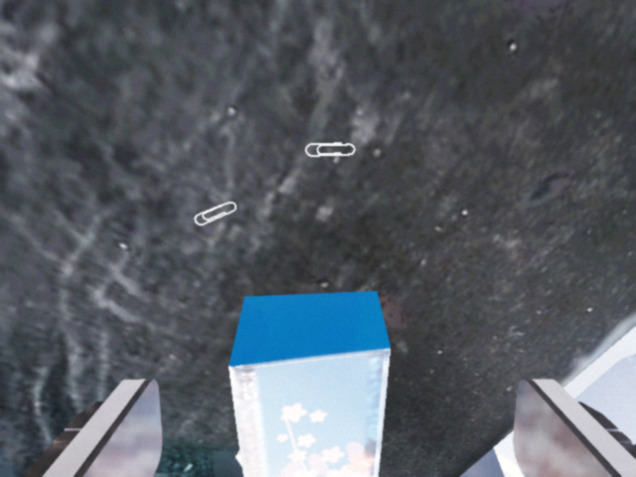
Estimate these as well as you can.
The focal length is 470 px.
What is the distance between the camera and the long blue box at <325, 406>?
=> 155 mm
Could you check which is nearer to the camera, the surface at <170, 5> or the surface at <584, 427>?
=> the surface at <584, 427>
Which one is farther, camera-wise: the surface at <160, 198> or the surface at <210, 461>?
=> the surface at <210, 461>
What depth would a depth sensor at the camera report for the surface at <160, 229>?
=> 286 mm
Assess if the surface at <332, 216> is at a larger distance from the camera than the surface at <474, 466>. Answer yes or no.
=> no
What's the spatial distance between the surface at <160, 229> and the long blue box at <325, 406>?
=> 175 mm
